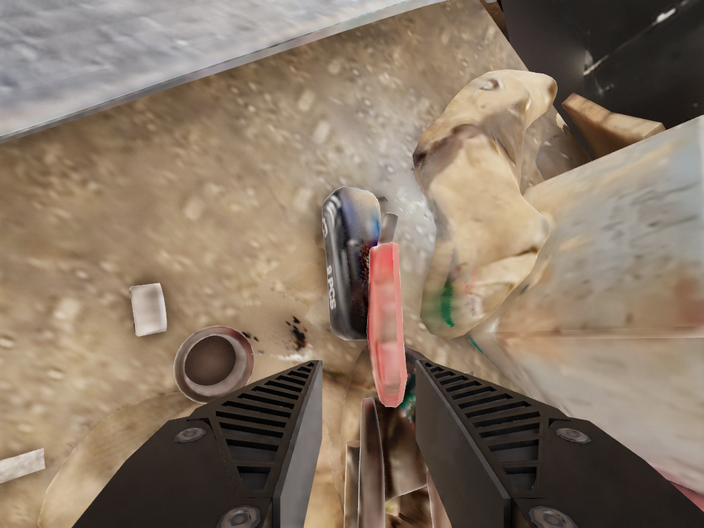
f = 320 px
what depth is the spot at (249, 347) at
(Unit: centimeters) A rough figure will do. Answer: 16 centimeters
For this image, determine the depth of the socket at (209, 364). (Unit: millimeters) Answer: 180 millimeters
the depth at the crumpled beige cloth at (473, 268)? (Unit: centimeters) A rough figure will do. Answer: 26 centimeters
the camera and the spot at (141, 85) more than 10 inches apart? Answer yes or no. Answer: No
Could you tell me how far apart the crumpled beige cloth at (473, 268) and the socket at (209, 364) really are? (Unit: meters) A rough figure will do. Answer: 0.20 meters
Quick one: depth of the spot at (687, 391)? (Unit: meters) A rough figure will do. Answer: 0.20 meters
